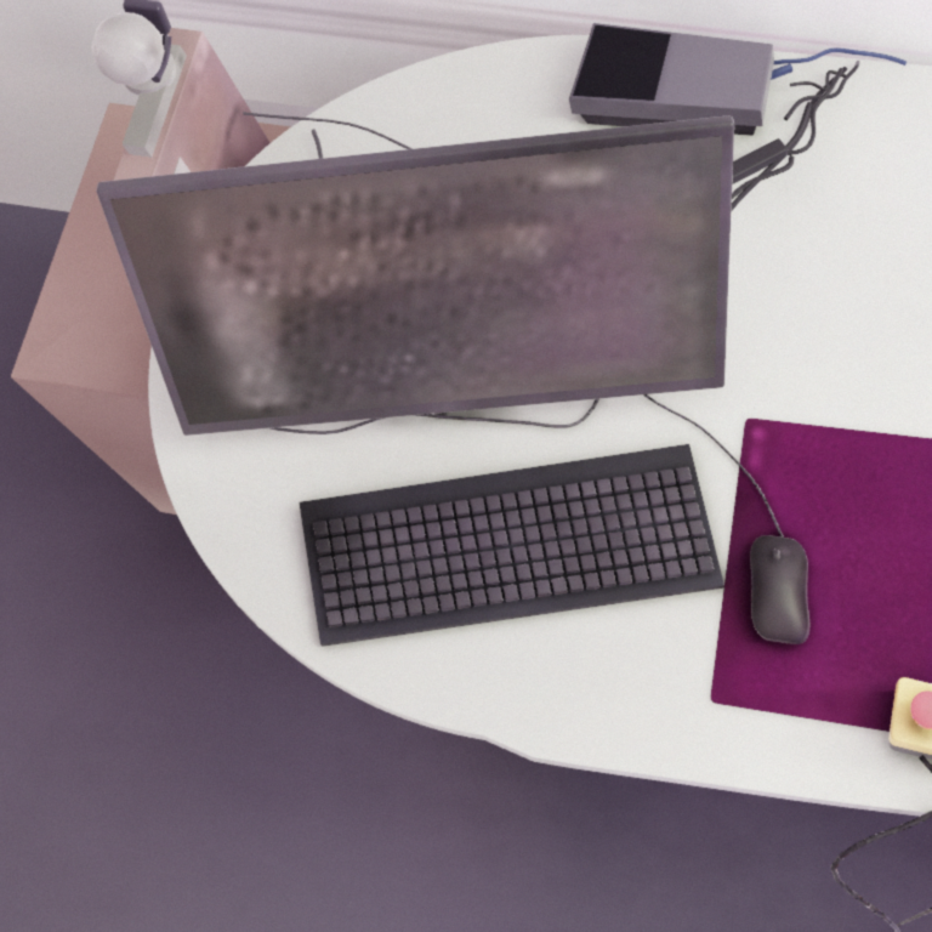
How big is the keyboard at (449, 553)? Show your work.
True size ~ 46.8 cm
Opposite edges: (309, 575), (707, 515)
Size in pixels = sqrt((707 - 309)**2 + (575 - 515)**2) = 402 px
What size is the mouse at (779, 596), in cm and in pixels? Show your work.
True size ~ 12.4 cm
Opposite edges: (778, 536), (780, 641)
Size in pixels = sqrt((780 - 778)**2 + (641 - 536)**2) = 105 px
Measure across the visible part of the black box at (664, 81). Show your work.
True size ~ 24.6 cm
Opposite edges: (577, 71), (767, 94)
Size in pixels = sqrt((767 - 577)**2 + (94 - 71)**2) = 191 px
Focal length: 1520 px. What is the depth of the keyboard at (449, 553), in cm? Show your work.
Depth = focal length * true size / size in pixels = 1520 * 46.8 / 402 = 177.0 cm
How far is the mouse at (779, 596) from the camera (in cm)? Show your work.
Depth = focal length * true size / size in pixels = 1520 * 12.4 / 105 = 179.5 cm
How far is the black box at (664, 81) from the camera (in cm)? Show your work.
Depth = focal length * true size / size in pixels = 1520 * 24.6 / 191 = 195.8 cm
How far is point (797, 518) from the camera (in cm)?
175.6
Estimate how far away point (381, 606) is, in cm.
174.6
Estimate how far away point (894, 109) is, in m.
1.970
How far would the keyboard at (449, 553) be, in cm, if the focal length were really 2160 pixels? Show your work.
Depth = focal length * true size / size in pixels = 2160 * 46.8 / 402 = 251.5 cm
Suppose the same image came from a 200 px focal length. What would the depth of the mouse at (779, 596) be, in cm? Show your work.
Depth = focal length * true size / size in pixels = 200 * 12.4 / 105 = 23.6 cm
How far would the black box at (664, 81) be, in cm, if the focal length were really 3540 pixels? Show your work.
Depth = focal length * true size / size in pixels = 3540 * 24.6 / 191 = 455.9 cm
